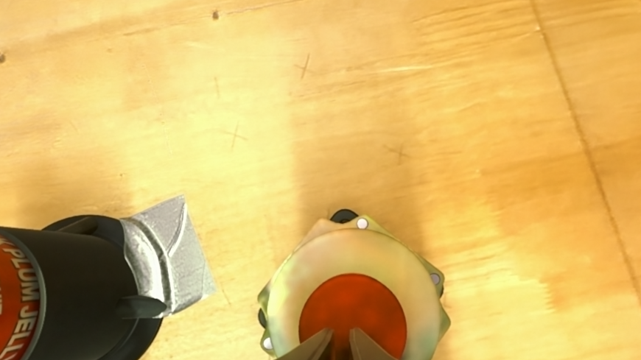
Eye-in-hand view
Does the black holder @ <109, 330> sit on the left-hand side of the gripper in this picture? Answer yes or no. yes
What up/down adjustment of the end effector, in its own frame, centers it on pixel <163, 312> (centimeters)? 7.8 cm down.
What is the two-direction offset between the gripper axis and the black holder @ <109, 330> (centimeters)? 13.1 cm left, 6.9 cm down.
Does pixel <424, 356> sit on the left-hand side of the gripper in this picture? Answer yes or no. no
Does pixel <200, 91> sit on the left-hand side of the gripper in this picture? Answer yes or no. yes
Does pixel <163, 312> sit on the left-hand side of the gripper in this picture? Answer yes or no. yes
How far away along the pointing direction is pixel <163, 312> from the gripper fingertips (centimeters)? Roughly 8.3 cm.
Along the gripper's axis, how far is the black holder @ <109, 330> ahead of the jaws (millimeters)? Approx. 62 mm.
